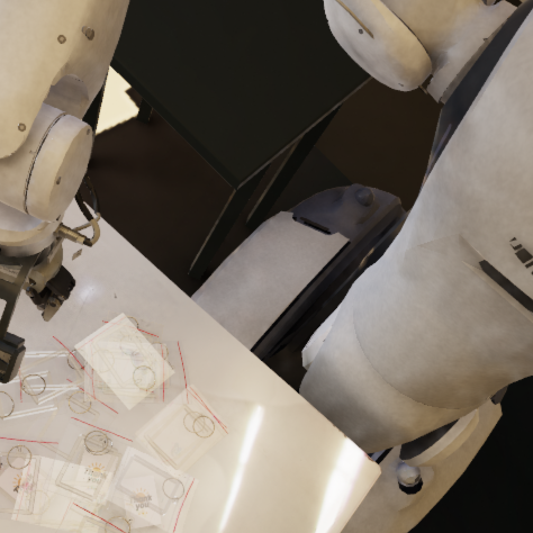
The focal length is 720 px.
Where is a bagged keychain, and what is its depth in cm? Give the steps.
Pixel: (90, 448)
Opposite edges: (57, 451), (121, 473)
Size in the image = sqrt((121 - 57)^2 + (473 - 451)^2) = 68 px
True size ≈ 7.0 cm
Depth = focal length * true size / size in the image = 720 * 7.0 / 68 = 74.1 cm
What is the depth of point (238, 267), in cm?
136.4
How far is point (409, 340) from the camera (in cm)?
81.5
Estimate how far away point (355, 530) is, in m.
1.268
